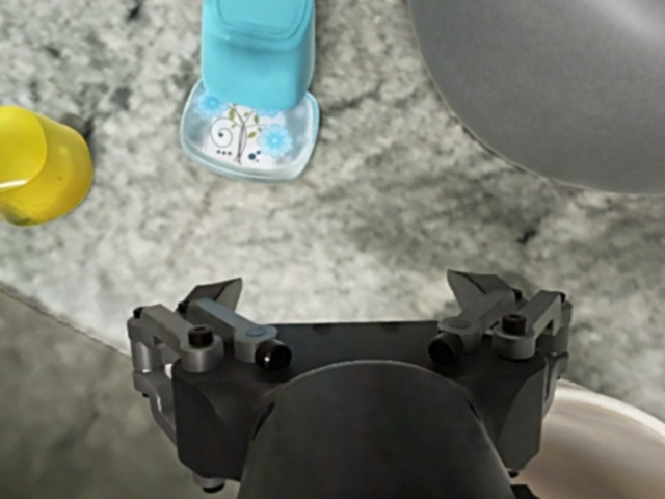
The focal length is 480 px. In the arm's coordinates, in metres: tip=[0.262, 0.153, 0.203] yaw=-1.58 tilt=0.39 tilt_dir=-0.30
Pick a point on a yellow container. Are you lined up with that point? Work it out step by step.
Yellow container: pixel (29, 179)
Where the gripper would land: (308, 297)
Gap right in the image ~ -0.236 m
Gap up in the image ~ 0.101 m
Image right, in the arm's axes = (cos(yaw), sin(yaw)) = (cos(-1.58), sin(-1.58)) = (-0.009, -1.000)
Image up, in the arm's axes = (-sin(yaw), cos(yaw)) = (1.000, -0.009)
Move = gap right * image right + gap up * image up = -0.236 * (-0.009, -1.000) + 0.101 * (1.000, -0.009) = (0.103, 0.235) m
Target = tip + move = (0.262, 0.153) + (0.103, 0.235) = (0.365, 0.388) m
Distance to move = sqrt(0.103**2 + 0.235**2) = 0.257 m
Lined up (within 0.02 m)? 0.257 >= 0.02, so no
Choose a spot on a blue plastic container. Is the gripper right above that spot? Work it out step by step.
Blue plastic container: pixel (253, 6)
Where the gripper would land: (308, 297)
Gap right in the image ~ -0.051 m
Gap up in the image ~ 0.259 m
Image right, in the arm's axes = (cos(yaw), sin(yaw)) = (cos(-1.58), sin(-1.58)) = (-0.009, -1.000)
Image up, in the arm's axes = (-sin(yaw), cos(yaw)) = (1.000, -0.009)
Move = gap right * image right + gap up * image up = -0.051 * (-0.009, -1.000) + 0.259 * (1.000, -0.009) = (0.259, 0.049) m
Target = tip + move = (0.262, 0.153) + (0.259, 0.049) = (0.521, 0.202) m
Distance to move = sqrt(0.259**2 + 0.049**2) = 0.264 m
Lined up (within 0.02 m)? 0.264 >= 0.02, so no
